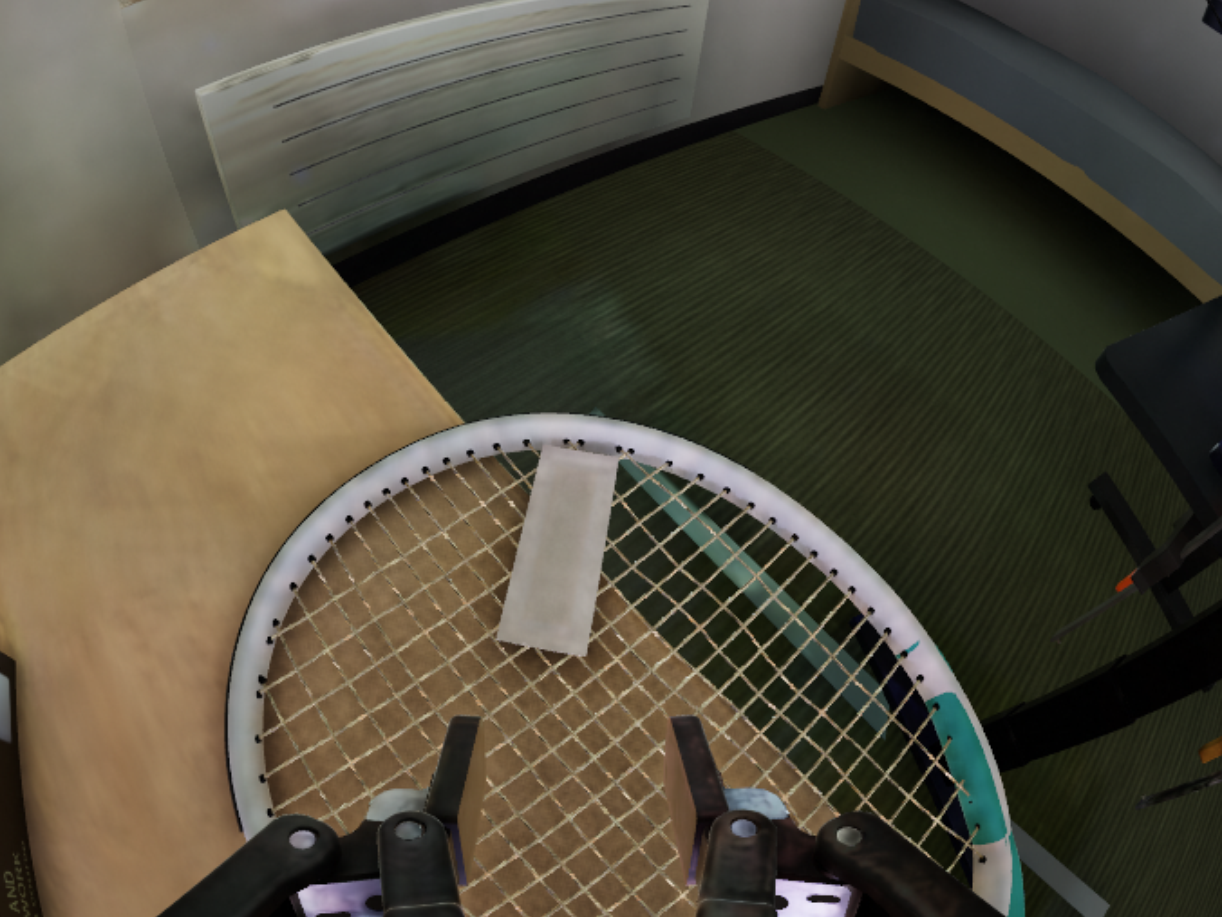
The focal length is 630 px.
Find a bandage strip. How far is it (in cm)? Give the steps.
Position in the image: (550, 581)
Edge pixels: (518, 542), (603, 557)
Span in pixels = √((603 − 518)² + (557 − 542)²) = 86 px
Actual span ≈ 3.6 cm
Distance = focal length × actual span ÷ span in pixels = 630 × 3.6 ÷ 86 = 26.4 cm
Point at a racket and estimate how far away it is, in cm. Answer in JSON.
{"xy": [832, 550], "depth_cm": 25.4}
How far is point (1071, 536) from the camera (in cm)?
112.0
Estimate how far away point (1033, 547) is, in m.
1.10
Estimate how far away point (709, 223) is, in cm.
173.3
